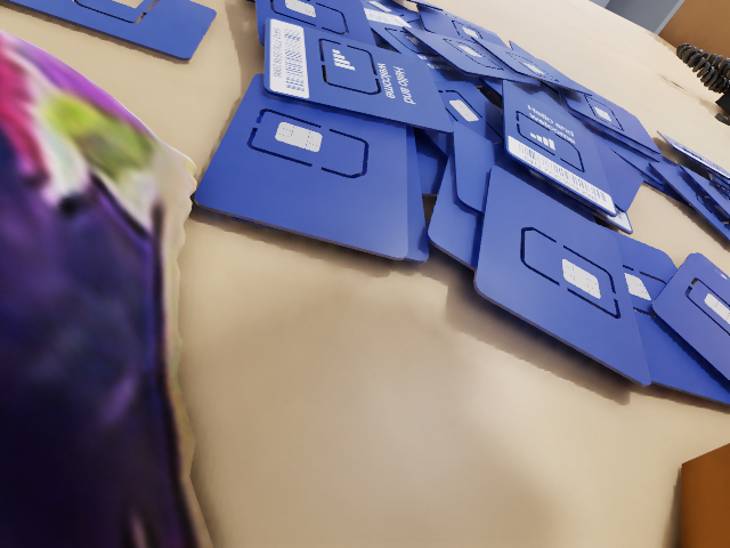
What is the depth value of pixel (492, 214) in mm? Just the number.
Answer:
107
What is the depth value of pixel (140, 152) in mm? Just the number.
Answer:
64
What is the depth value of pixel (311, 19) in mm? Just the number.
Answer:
149
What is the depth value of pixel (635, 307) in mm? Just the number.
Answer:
111
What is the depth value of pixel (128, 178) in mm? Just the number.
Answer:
59
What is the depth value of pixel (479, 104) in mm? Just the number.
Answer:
163
